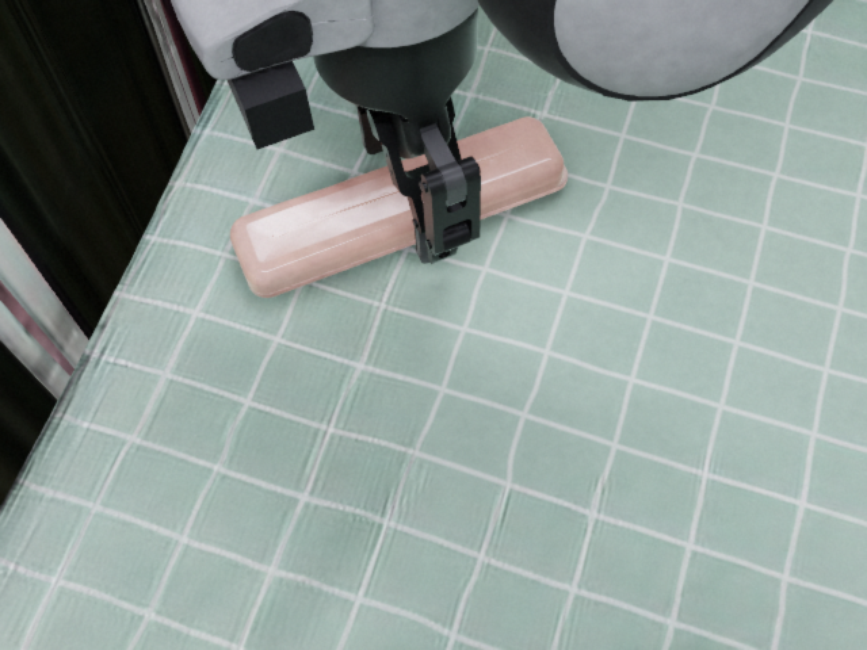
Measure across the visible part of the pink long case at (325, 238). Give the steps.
Real size ≈ 4.5 cm
Edge pixels: (309, 193), (337, 269)
Apparent size = √((337 - 309)² + (269 - 193)²) = 81 px
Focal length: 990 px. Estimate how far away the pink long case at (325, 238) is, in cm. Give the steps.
Distance = focal length · real size / apparent size = 990 · 4.5 / 81 = 55.0 cm
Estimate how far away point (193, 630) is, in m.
0.465
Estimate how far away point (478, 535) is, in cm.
48.3
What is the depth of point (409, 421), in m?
0.511
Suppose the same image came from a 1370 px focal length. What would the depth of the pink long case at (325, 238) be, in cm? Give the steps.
Distance = focal length · real size / apparent size = 1370 · 4.5 / 81 = 76.1 cm
